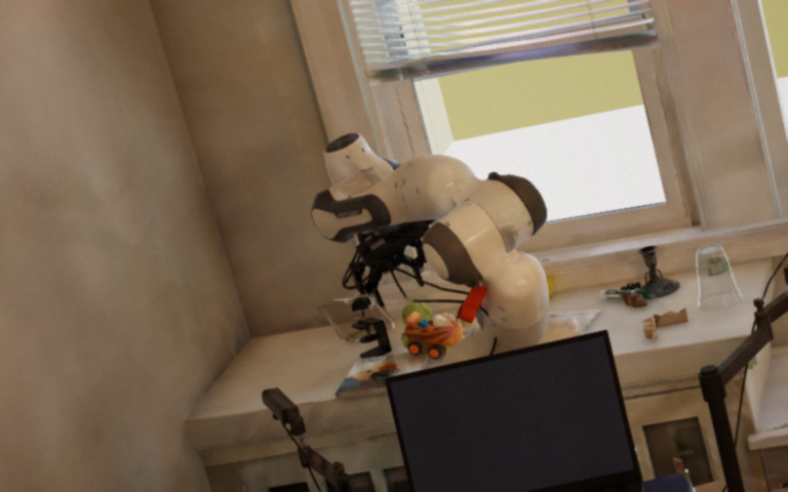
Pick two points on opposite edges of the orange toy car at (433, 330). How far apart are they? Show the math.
Physical size ≈ 8.2 cm
Endpoints: (429, 355), (436, 315)
Size in pixels = √((436 - 429)² + (355 - 315)²) = 41 px
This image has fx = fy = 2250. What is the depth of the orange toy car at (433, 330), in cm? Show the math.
Depth = focal length · physical size / size in pixels = 2250 · 8.2 / 41 = 450.0 cm
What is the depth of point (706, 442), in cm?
427.6
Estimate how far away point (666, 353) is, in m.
4.210
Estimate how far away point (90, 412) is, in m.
4.104
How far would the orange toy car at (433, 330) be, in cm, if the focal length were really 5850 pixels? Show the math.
Depth = focal length · physical size / size in pixels = 5850 · 8.2 / 41 = 1170.0 cm
